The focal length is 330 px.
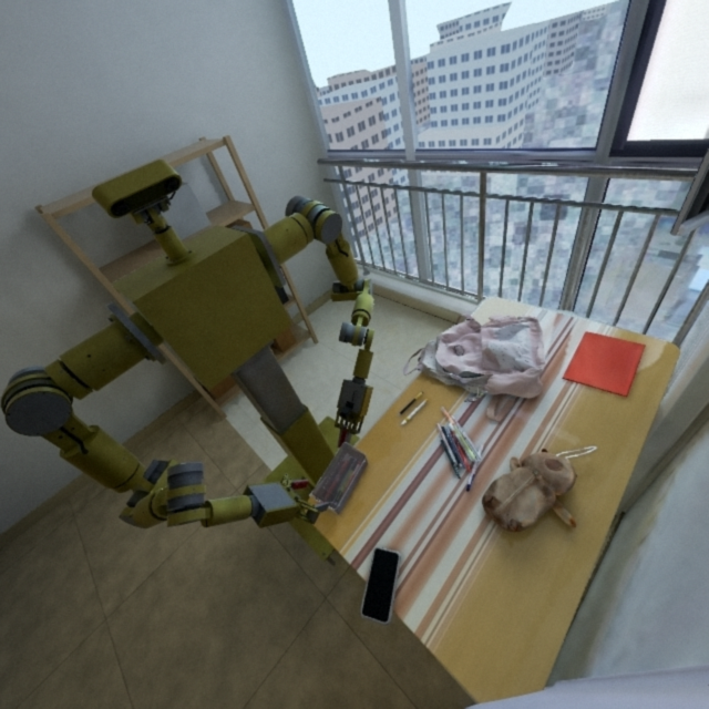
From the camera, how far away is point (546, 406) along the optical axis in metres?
1.05

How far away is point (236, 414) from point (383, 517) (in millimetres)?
1726

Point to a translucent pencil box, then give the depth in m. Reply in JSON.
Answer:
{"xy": [346, 475], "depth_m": 0.979}

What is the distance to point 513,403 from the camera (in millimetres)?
1088

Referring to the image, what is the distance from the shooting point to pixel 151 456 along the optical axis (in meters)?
2.30

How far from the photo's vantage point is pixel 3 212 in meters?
1.54

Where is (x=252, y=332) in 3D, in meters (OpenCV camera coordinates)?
(-0.278, -0.059, 0.899)

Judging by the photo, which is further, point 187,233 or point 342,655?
point 187,233

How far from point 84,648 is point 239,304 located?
1.94 meters

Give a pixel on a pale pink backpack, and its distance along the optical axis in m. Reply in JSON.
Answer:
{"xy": [517, 357], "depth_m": 1.096}

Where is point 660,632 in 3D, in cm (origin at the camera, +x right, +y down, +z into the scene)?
(44.7, 40.5, 48.2)

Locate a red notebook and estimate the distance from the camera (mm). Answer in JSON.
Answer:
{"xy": [619, 356], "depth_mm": 1111}

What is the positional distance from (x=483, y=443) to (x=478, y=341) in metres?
0.40

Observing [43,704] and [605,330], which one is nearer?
[605,330]

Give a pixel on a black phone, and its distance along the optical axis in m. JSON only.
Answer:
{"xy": [372, 608], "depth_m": 0.788}

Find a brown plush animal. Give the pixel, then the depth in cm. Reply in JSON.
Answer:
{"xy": [552, 478], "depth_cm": 83.2}

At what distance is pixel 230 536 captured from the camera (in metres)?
1.77

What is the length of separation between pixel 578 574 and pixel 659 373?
69.2 centimetres

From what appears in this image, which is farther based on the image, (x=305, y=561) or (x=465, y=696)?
(x=305, y=561)

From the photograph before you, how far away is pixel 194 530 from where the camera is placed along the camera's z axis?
6.058 feet

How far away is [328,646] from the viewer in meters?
1.35

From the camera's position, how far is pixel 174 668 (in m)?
1.43
